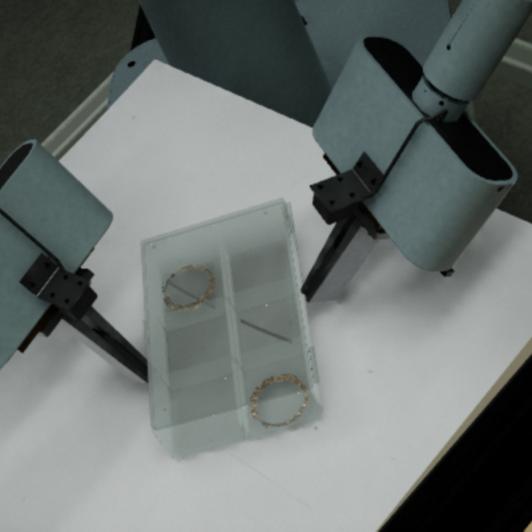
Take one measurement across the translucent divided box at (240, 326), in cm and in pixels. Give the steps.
Physical span ≈ 12.6 cm
Opposite edges: (146, 342), (308, 316)
Span in the image = √((308 − 146)² + (342 − 316)²) = 164 px
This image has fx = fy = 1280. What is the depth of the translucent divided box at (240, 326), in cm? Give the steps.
Distance = focal length × physical span ÷ span in the image = 1280 × 12.6 ÷ 164 = 98.3 cm
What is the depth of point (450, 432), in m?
0.895
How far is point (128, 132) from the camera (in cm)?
120.0
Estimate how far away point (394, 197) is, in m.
0.876
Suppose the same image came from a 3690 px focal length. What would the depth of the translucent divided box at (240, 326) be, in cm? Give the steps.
Distance = focal length × physical span ÷ span in the image = 3690 × 12.6 ÷ 164 = 283.5 cm
